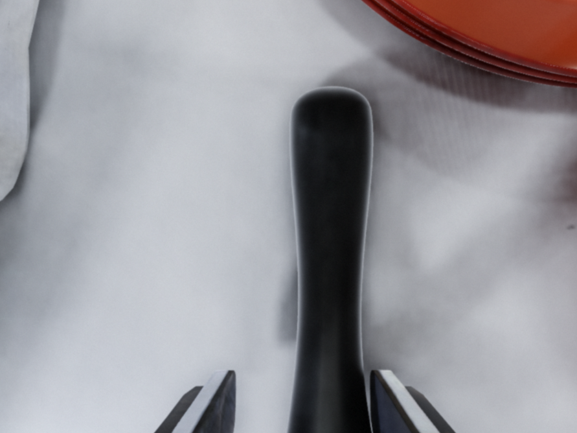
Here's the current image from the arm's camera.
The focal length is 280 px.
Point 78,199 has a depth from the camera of 12.5 centimeters.
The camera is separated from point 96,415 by 11.3 centimeters.
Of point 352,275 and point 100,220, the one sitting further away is point 100,220.
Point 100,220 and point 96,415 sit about 7.9 centimeters from each other.
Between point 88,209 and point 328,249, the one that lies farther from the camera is point 88,209.
